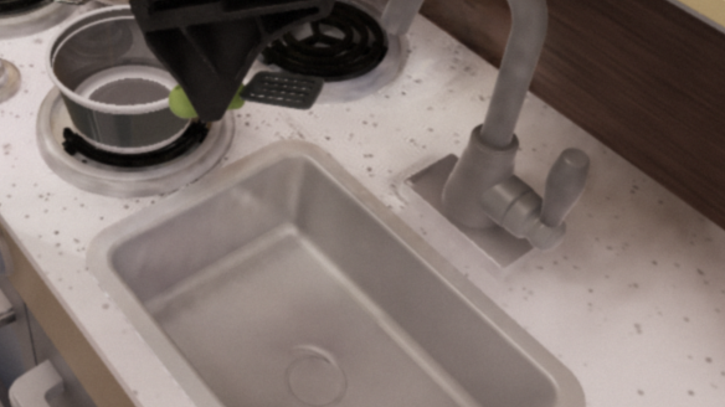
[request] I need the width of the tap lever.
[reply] The tap lever: about 21 millimeters.
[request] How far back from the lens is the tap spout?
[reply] I'd estimate 506 millimeters.
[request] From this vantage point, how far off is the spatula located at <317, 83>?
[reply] Close to 516 millimeters.
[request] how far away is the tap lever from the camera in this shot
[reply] I'd say 523 millimeters.
